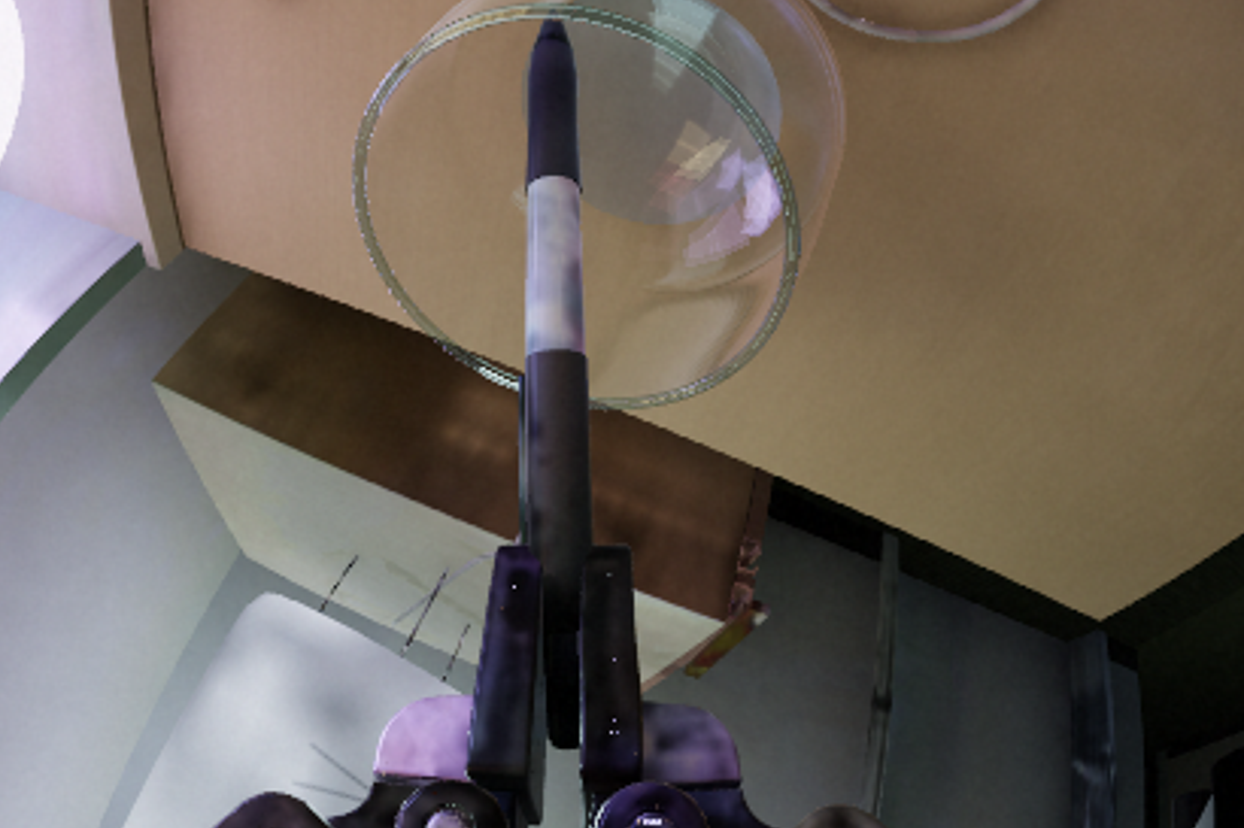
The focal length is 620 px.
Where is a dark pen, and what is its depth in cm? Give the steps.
Position in the image: (541, 492)
Opposite edges: (519, 383), (587, 383)
Apparent size = 587 - 519 = 68 px
Actual size ~ 1.0 cm
Distance = focal length * actual size / apparent size = 620 * 1.0 / 68 = 9.1 cm
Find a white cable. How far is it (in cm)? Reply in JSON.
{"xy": [978, 28], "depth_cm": 10.6}
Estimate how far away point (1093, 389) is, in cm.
17.3
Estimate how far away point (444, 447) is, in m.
0.498
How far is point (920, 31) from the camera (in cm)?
11.4
